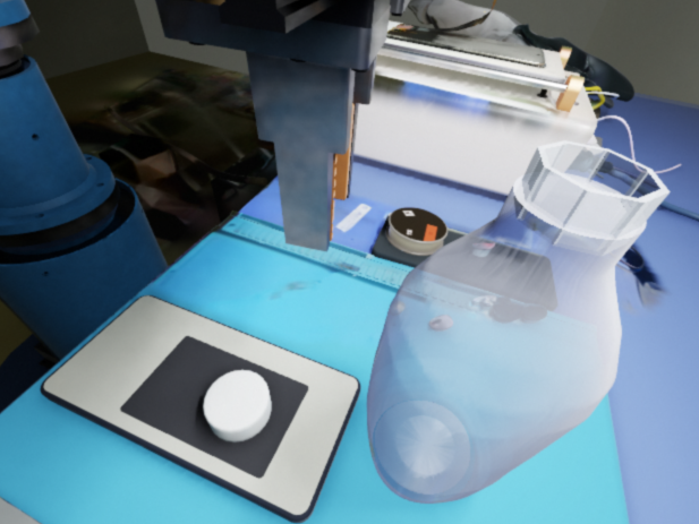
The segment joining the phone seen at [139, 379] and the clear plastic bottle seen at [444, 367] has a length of 17 cm.
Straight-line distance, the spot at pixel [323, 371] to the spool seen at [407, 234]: 13 cm.
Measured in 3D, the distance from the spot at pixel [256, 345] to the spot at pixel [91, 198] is 26 cm.
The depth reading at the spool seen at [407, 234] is 27 cm.
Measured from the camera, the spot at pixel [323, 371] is 19 cm away.
